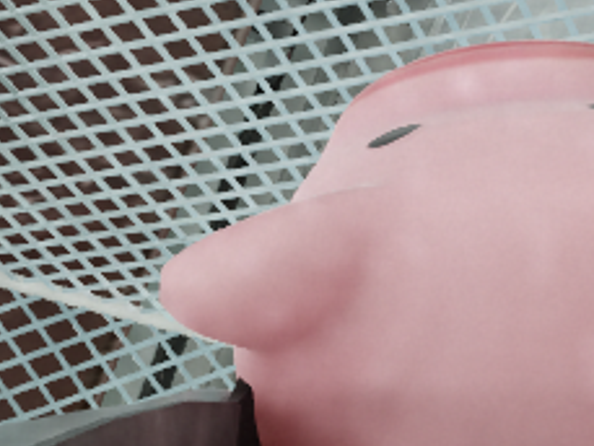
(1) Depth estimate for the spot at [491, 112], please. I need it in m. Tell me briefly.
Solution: The spot at [491, 112] lies at roughly 0.09 meters from the camera.
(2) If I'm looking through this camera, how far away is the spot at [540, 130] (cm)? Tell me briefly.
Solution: From the lens, the spot at [540, 130] is about 9 centimeters away.
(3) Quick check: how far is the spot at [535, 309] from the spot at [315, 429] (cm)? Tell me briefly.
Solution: Straight-line distance, the spot at [535, 309] to the spot at [315, 429]: 1 centimeter.
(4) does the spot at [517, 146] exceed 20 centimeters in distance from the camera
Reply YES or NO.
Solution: NO
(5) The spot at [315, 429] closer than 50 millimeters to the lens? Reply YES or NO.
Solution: NO
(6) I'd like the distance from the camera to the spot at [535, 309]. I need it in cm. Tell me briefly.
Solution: The spot at [535, 309] is at a depth of 9 centimeters.
